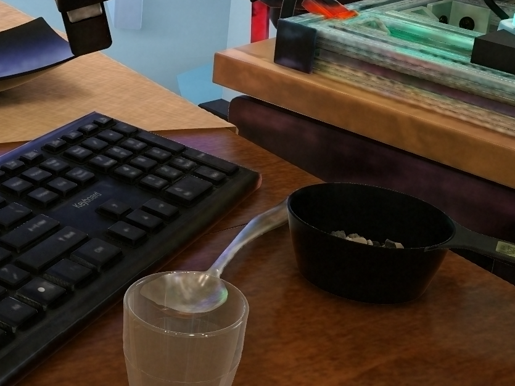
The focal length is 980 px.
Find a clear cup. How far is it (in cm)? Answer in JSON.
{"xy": [170, 329], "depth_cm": 42.5}
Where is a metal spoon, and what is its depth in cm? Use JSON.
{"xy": [259, 225], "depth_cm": 58.4}
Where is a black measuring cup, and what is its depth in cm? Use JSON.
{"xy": [360, 207], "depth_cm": 58.8}
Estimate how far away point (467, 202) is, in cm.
72.3
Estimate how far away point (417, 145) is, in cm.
73.0
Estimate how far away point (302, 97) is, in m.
0.792
